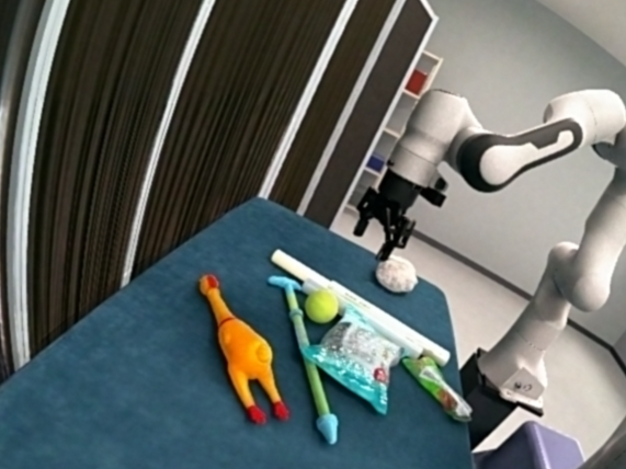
the yellow green ball camera range: 0.784 m
gripper opening for the yellow green ball: 0.066 m
